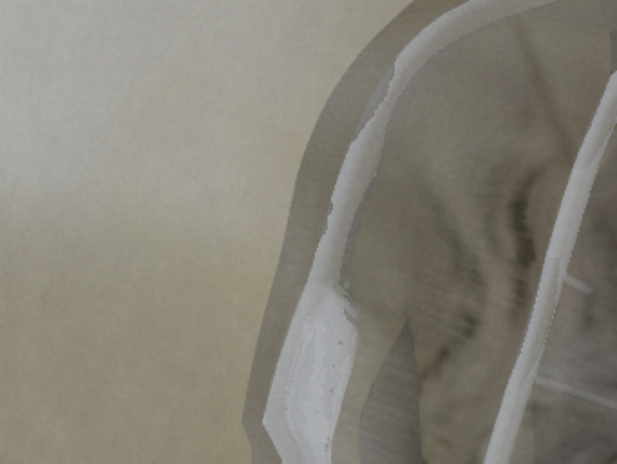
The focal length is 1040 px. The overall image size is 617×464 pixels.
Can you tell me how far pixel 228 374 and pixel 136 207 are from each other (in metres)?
0.050

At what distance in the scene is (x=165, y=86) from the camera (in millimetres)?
264

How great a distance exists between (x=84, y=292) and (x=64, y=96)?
53 millimetres

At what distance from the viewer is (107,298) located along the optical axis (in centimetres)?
27.5

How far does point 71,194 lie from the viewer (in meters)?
0.282

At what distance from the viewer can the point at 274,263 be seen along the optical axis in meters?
0.245

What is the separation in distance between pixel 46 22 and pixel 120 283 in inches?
3.00

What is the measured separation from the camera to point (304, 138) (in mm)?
240

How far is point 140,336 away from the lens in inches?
10.57

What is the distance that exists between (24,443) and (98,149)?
0.274 feet

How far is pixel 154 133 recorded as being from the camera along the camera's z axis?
26.6cm

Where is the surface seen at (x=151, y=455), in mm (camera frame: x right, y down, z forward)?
(-39, 56, 266)

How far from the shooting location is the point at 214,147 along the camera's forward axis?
25.5cm

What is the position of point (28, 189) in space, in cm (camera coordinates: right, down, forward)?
(-7.7, -1.2, 29.2)

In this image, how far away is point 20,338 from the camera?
0.961 ft

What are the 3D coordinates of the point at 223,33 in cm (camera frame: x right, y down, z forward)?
(-2.1, -4.8, 25.3)
